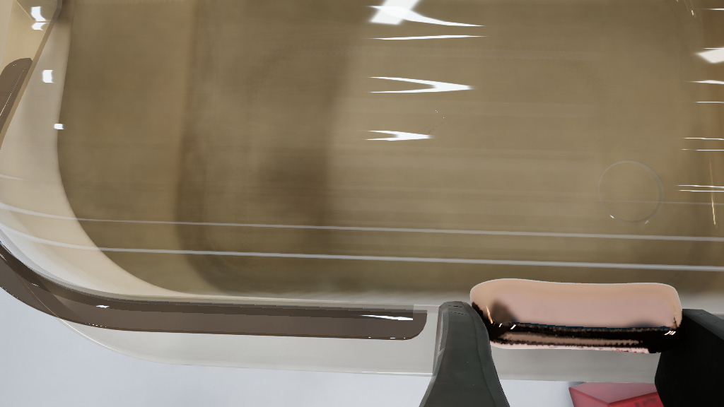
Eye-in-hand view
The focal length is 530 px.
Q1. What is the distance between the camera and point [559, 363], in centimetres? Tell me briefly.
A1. The camera is 16.3cm from point [559, 363].

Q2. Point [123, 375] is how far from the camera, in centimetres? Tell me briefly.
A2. Maybe 29.5cm.

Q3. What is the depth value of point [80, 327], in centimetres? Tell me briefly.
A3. 16.6cm or so.

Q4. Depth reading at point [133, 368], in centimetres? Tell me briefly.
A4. 29.6cm from the camera.

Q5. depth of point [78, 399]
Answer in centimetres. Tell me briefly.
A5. It's 29.3cm away.

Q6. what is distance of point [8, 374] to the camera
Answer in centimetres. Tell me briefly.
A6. Approximately 29.6cm.

